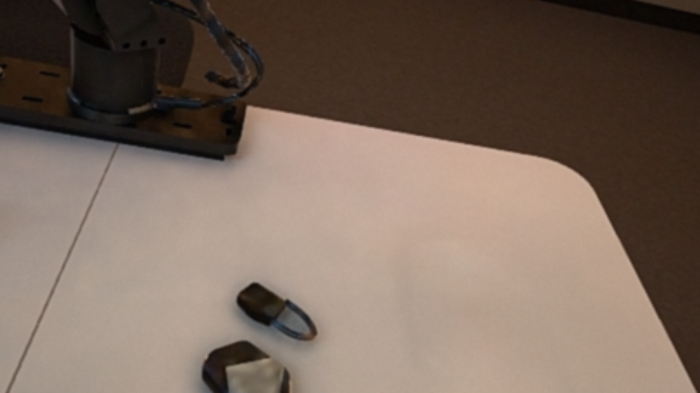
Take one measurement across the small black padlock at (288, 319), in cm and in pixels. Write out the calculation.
Physical span ≈ 5.2 cm
Edges: (240, 293), (316, 335)
Span in pixels = √((316 − 240)² + (335 − 293)²) = 87 px
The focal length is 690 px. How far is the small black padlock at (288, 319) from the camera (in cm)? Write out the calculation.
Distance = focal length × physical span / span in pixels = 690 × 5.2 / 87 = 41.2 cm
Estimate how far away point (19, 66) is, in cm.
54.1
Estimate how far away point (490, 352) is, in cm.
43.0
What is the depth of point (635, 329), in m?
0.476
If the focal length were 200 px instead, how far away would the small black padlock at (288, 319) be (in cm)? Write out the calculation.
Distance = focal length × physical span / span in pixels = 200 × 5.2 / 87 = 12.0 cm
